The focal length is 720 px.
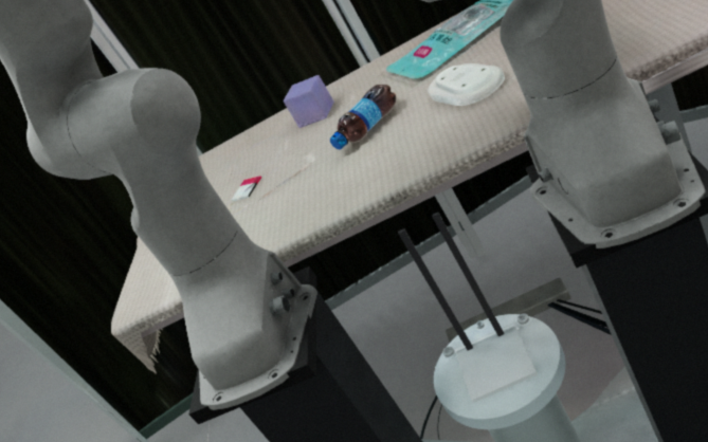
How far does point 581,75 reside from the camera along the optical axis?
77.9cm

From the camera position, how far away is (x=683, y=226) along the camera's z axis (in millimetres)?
871

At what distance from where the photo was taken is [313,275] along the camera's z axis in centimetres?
103.9

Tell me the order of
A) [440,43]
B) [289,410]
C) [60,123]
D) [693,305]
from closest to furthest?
[60,123], [693,305], [289,410], [440,43]

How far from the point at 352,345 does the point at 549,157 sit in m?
0.454

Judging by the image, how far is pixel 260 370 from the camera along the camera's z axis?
88.5cm

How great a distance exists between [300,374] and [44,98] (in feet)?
1.421

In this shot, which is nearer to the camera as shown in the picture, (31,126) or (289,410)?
(31,126)

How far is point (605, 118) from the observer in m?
0.789

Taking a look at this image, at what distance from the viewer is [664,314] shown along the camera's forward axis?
0.943 metres

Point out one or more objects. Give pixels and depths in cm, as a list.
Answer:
- brown cola bottle (354,129): 129.7 cm
- purple cube (305,111): 149.5 cm
- teal plastic package (454,32): 144.6 cm

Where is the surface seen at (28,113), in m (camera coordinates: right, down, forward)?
(-0.367, -0.121, 0.808)

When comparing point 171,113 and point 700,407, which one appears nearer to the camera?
point 171,113

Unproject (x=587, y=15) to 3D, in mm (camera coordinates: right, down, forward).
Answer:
(242, -213, 753)

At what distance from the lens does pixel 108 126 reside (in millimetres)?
761

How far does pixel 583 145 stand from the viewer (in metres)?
0.792

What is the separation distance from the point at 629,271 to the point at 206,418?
55.7 centimetres

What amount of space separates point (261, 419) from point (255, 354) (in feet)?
0.598
